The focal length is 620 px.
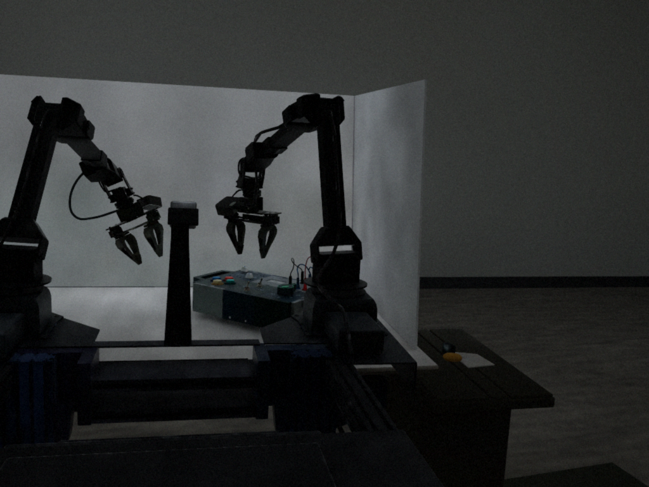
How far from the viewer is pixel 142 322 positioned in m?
1.55

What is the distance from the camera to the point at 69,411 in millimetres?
959

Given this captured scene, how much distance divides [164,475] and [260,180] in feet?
3.31

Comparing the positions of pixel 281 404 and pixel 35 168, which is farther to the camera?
pixel 35 168

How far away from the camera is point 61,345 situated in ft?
3.27

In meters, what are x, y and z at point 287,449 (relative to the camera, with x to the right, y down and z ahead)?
(-0.040, 0.221, 0.665)

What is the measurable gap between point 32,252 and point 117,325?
502 millimetres

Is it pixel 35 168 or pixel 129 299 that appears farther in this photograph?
pixel 129 299

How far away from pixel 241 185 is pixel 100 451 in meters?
0.91

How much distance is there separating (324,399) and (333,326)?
12.4 centimetres

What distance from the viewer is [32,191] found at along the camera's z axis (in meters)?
1.10

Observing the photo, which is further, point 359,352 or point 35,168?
point 35,168

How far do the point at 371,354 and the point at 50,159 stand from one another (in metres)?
0.69

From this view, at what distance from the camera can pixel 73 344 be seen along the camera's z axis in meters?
1.01

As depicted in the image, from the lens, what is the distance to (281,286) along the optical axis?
1530 millimetres

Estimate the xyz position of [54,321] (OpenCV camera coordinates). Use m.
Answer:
(-0.485, 0.139, 1.110)

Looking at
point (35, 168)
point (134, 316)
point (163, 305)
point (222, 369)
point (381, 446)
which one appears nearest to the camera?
point (381, 446)

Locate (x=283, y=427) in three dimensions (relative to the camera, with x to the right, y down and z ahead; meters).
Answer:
(-0.069, 0.309, 1.038)

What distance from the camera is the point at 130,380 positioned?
0.96m

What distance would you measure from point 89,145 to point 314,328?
2.083ft

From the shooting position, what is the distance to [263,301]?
59.01 inches

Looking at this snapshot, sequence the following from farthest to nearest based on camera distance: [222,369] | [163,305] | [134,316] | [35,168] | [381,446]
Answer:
[163,305]
[134,316]
[35,168]
[222,369]
[381,446]

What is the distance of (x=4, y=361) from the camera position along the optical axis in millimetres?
920
